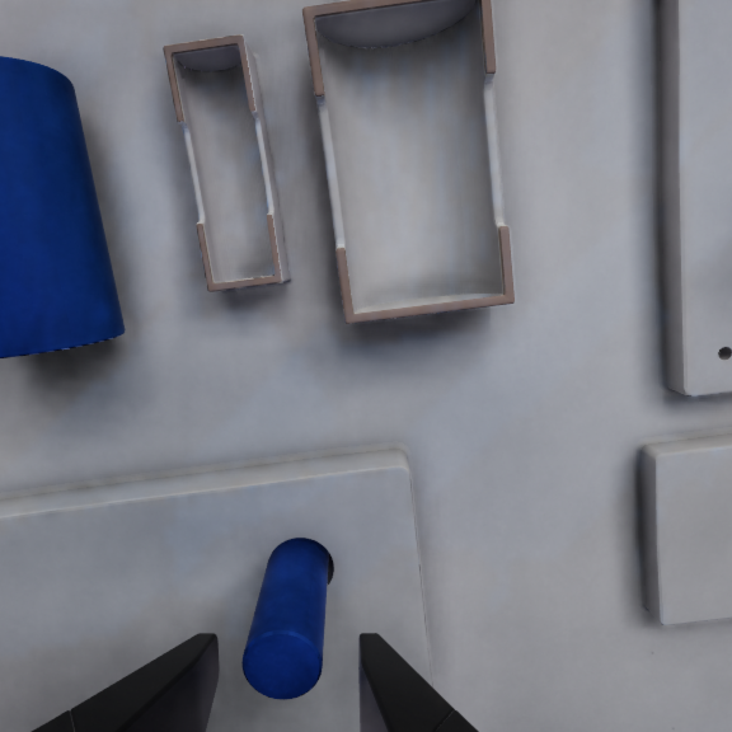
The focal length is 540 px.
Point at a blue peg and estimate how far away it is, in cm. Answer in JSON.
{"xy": [292, 583], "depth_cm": 12.1}
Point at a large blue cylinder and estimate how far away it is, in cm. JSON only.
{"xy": [26, 215], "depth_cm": 10.9}
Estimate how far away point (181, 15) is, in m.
0.129
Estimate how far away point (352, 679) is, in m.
0.147
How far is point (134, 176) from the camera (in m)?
0.136
